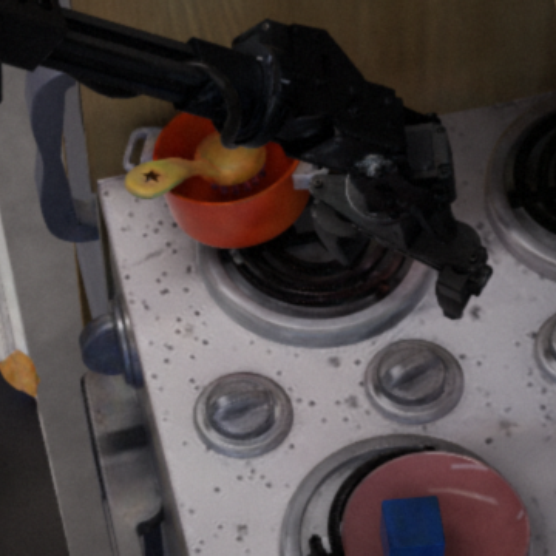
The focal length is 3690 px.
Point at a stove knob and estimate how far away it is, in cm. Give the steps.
Position in the image: (241, 402)
Edges: (205, 408), (274, 408)
Apparent span = 274 - 205 = 69 px
Actual span ≈ 3.7 cm
Depth = focal length * actual span / apparent span = 3690 * 3.7 / 69 = 197.9 cm
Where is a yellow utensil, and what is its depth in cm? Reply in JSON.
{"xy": [170, 170], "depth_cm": 203.3}
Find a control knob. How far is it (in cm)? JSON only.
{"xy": [96, 339], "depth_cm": 210.3}
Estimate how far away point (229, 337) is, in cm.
204.5
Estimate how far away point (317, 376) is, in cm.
202.7
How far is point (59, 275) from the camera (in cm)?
281.8
